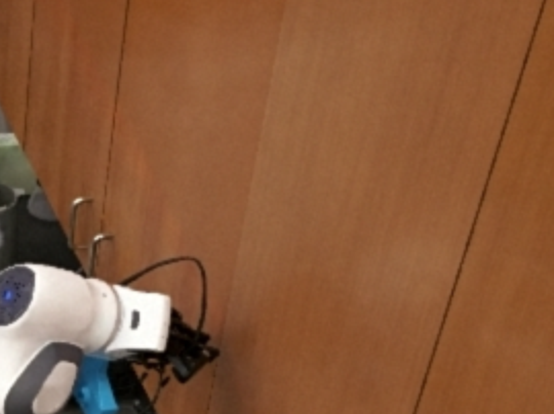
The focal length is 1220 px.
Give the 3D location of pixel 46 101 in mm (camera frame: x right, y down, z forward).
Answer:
(-417, -192, 2180)

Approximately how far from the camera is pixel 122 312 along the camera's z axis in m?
1.36

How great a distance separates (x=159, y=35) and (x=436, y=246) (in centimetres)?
69.6

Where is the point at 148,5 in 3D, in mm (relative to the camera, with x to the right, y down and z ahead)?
(-177, -280, 1683)

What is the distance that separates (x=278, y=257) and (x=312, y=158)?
0.485 ft

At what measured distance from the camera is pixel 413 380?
1.14 metres

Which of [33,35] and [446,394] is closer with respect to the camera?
[446,394]

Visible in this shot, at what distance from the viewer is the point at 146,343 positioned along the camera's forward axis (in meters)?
1.34

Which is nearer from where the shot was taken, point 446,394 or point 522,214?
point 522,214

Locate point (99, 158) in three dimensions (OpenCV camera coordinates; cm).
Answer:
(-28.3, -7.7, 193.0)

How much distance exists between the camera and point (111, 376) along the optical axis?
8.160 feet

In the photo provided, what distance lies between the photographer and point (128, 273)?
1.86 meters

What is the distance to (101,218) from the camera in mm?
1948

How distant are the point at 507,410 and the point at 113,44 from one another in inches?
39.36

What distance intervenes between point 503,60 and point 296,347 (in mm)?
488

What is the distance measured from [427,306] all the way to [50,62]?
1.21 m

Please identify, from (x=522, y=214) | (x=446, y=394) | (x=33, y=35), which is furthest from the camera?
(x=33, y=35)

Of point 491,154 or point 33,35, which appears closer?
point 491,154

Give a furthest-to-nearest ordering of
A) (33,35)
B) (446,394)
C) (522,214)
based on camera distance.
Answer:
(33,35)
(446,394)
(522,214)

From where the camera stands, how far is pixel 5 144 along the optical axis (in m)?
3.05

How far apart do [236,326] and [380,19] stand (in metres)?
0.50

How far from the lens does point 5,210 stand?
8.785ft

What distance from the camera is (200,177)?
1.57 meters
